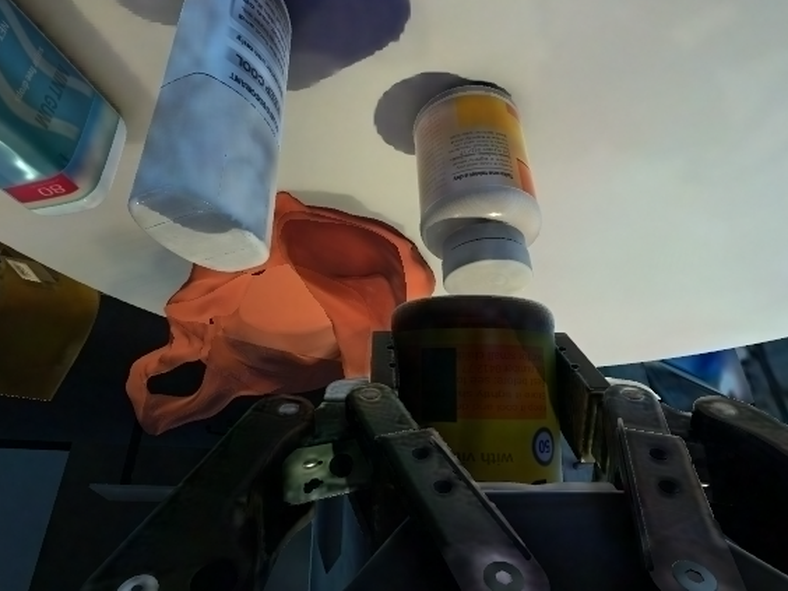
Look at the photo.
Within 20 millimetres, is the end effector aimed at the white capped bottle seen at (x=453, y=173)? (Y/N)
N

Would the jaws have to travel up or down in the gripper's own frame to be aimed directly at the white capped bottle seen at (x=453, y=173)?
up

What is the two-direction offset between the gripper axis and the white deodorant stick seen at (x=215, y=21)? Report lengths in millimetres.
left: 81 millimetres, up: 106 millimetres

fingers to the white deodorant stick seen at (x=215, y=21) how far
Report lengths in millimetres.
138 millimetres

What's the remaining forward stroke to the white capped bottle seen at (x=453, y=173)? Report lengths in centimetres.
7.9 centimetres

